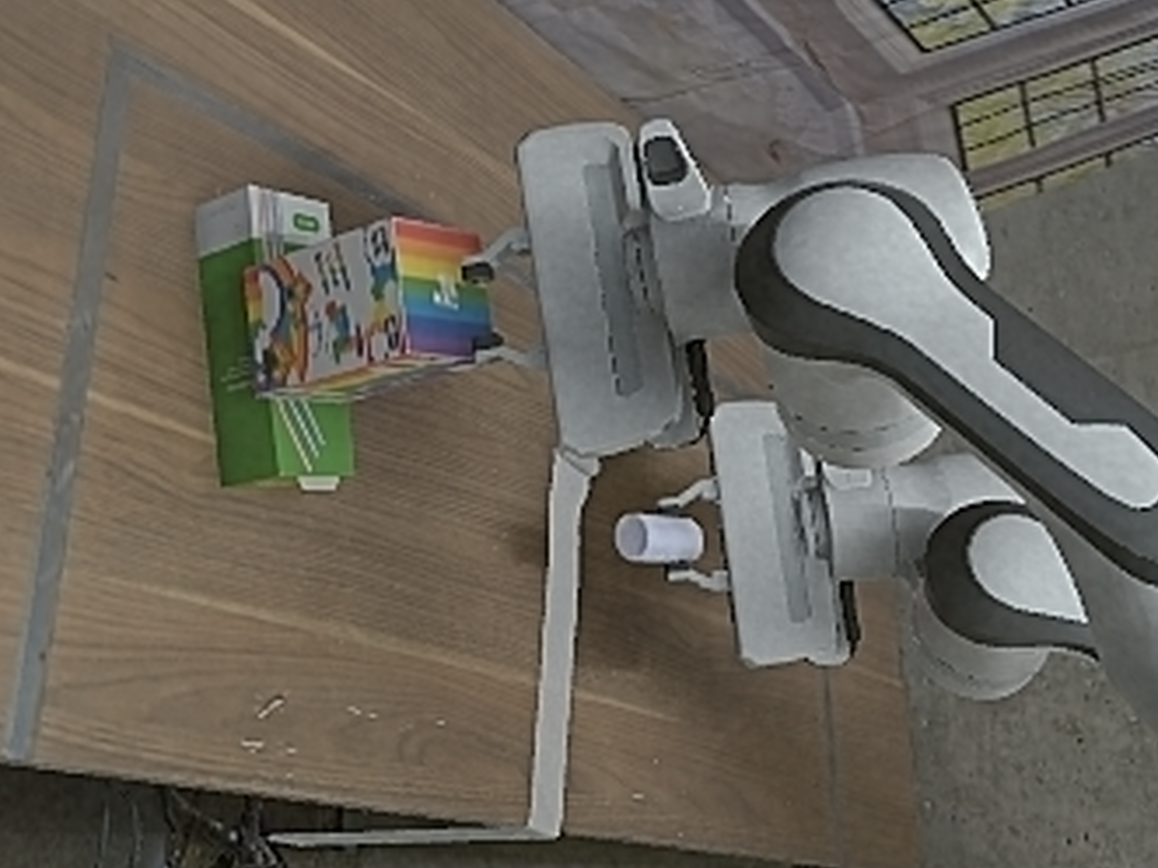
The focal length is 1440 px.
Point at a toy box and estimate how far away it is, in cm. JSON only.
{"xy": [418, 320], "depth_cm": 86.4}
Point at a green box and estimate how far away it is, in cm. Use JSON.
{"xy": [239, 236], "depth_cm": 96.9}
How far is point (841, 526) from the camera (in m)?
1.06
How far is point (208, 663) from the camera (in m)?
0.92
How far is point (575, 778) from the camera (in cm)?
119.5
